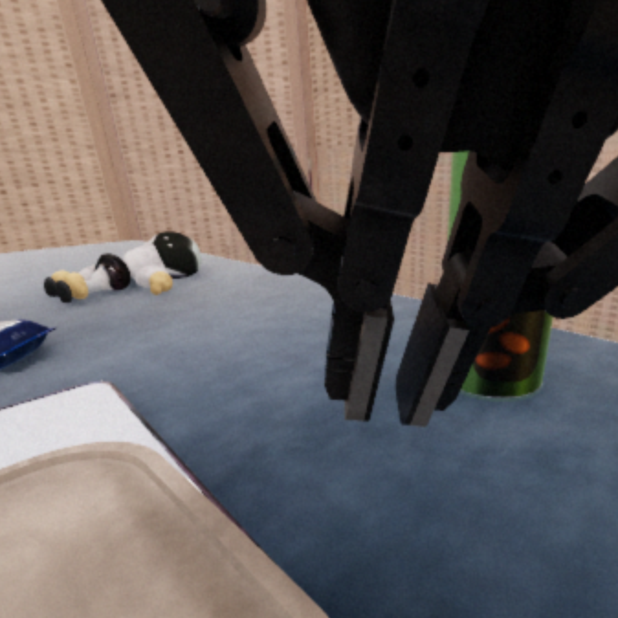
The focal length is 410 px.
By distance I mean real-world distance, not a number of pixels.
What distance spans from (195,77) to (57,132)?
4.182 ft

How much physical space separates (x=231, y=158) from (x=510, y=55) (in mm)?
49

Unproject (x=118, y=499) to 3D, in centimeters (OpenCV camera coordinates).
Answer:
(-4.9, 5.5, 11.8)

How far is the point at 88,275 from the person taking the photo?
23.25 inches

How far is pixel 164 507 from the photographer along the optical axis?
0.115 m

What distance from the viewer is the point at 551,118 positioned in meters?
0.063

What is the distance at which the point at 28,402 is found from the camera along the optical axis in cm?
28.4

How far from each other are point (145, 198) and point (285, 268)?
3.958 ft

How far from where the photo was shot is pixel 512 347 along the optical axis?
0.222 m

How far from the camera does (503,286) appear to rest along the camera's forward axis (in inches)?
3.32

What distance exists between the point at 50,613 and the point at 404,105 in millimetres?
118

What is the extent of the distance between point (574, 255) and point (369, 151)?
5.2 cm

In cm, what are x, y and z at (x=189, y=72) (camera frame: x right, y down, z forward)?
(-1.6, -3.5, 7.2)

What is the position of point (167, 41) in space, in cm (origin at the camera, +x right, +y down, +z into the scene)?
(-1.9, -3.8, 7.1)

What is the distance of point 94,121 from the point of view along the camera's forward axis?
1164 mm

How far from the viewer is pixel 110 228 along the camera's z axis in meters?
1.233

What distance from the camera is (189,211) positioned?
118.4 centimetres
